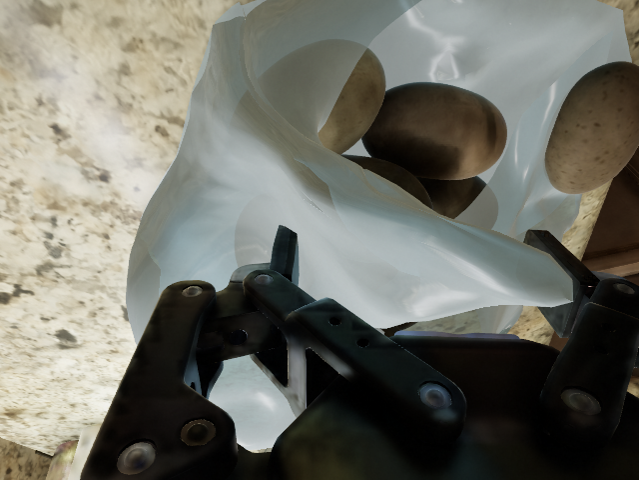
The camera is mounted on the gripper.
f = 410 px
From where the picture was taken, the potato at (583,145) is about 0.20 metres away.
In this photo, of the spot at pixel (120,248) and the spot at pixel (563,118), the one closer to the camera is the spot at pixel (563,118).
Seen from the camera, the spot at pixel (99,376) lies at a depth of 0.39 metres.
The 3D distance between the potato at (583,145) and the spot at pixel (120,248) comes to 0.28 metres.
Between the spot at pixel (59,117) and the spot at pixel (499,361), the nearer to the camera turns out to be the spot at pixel (499,361).
